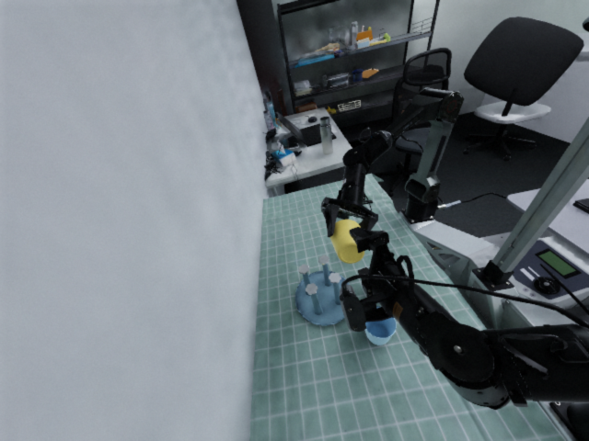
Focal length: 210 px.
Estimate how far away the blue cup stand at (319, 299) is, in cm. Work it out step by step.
Real span ~ 20.0 cm
Endpoints: (319, 325), (320, 256)
Span in pixels = sqrt((320 - 319)**2 + (325 - 256)**2) = 69 px
Distance from the camera = focal length * real span / span in pixels = 210 * 20.0 / 69 = 60.9 cm
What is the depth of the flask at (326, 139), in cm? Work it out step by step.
Real span ~ 23.7 cm
Endpoints: (324, 116), (328, 155)
Span in pixels = sqrt((328 - 324)**2 + (155 - 116)**2) = 39 px
Distance from the camera = focal length * real span / span in pixels = 210 * 23.7 / 39 = 127.6 cm
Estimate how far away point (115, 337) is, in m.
0.223
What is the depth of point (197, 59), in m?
0.626
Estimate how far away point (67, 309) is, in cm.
18.7
